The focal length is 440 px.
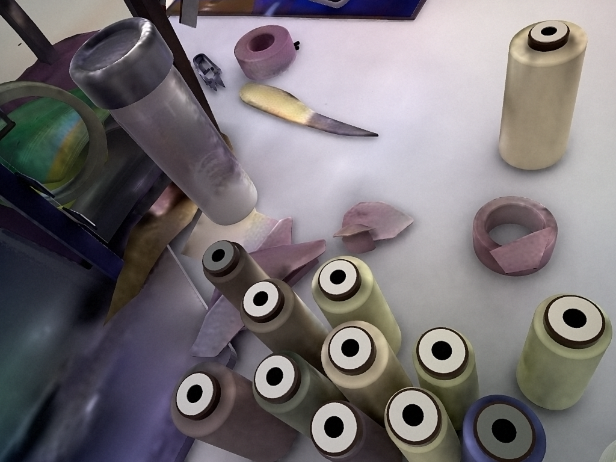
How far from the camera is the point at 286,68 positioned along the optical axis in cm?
61.8

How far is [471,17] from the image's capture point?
556 millimetres

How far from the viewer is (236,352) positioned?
0.41 meters

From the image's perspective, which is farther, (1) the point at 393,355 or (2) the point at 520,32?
(2) the point at 520,32

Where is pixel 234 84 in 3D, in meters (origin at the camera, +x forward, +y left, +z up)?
(0.642, 0.107, 0.213)

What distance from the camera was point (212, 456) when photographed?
14.33 inches

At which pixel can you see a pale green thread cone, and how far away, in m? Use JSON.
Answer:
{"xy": [583, 332], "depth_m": 0.218}

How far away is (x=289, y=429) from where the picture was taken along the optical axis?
332 mm

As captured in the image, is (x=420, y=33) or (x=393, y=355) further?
(x=420, y=33)

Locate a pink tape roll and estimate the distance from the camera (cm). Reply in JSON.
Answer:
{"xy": [260, 55], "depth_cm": 60.2}

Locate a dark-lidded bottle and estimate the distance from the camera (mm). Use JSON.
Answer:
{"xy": [170, 120], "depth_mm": 369}

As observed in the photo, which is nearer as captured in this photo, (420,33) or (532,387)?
(532,387)

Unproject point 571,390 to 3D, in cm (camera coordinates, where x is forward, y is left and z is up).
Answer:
(26.3, -15.7, -9.5)

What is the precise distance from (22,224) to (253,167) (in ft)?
0.94

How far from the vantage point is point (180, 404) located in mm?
257

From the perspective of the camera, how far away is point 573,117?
43.0 cm

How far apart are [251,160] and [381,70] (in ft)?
0.66

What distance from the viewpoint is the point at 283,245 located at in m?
0.44

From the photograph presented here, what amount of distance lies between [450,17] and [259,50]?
0.873ft

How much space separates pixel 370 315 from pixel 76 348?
12.97 inches
